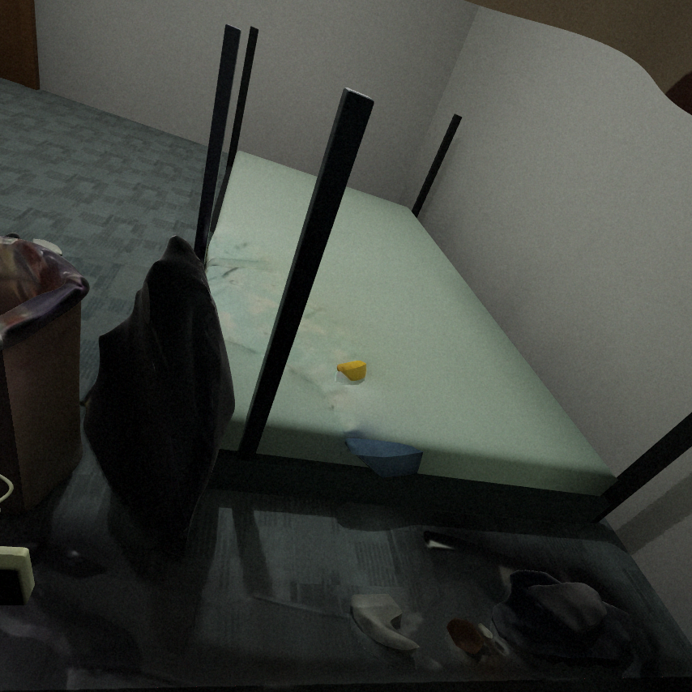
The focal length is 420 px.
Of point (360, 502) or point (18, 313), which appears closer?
point (18, 313)

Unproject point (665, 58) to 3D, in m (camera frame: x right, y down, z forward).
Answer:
(0.168, -0.150, 0.233)

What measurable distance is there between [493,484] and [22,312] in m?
0.900

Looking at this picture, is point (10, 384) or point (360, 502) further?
point (360, 502)

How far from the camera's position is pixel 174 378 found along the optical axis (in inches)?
21.89

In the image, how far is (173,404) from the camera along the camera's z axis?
22.30 inches

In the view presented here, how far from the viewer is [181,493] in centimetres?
56.4

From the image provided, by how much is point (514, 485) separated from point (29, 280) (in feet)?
3.278

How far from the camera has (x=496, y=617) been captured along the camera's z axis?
0.724 meters

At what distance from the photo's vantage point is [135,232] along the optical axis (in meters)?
1.481

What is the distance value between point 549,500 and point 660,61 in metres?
0.945

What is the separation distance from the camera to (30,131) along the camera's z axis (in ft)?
6.163

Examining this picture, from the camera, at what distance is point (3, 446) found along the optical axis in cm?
53.4

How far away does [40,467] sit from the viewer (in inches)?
24.02

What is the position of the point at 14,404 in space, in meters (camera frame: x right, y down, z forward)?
(-0.411, 0.074, 0.509)

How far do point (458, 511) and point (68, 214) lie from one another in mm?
1516

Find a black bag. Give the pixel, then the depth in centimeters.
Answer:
(163, 451), 61.4 centimeters

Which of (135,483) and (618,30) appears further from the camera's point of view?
(135,483)
